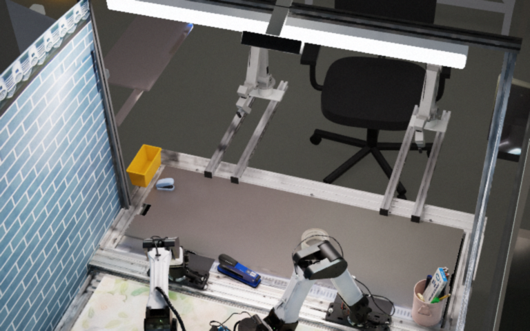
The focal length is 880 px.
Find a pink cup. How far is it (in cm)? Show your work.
Pixel: (434, 314)
Opposite edges: (413, 301), (442, 304)
Apparent span = √((442 - 413)² + (304 - 301)²) = 29 px
Real span ≈ 8.9 cm
Distance from the camera = focal length × real span / apparent span = 880 × 8.9 / 29 = 270.1 cm
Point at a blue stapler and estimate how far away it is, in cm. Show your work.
Pixel: (227, 265)
Opposite edges: (218, 261), (260, 282)
Apparent span = √((260 - 218)² + (282 - 261)²) = 47 px
Real span ≈ 15.4 cm
Distance from the camera = focal length × real span / apparent span = 880 × 15.4 / 47 = 288.3 cm
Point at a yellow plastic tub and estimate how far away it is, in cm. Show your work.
Pixel: (141, 172)
Opposite edges: (132, 184), (156, 146)
Apparent span = √((156 - 132)² + (184 - 146)²) = 45 px
Real span ≈ 16.6 cm
Distance from the camera = focal length × real span / apparent span = 880 × 16.6 / 45 = 324.6 cm
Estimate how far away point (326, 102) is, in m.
3.982
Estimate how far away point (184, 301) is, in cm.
283.9
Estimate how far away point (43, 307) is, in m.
2.718
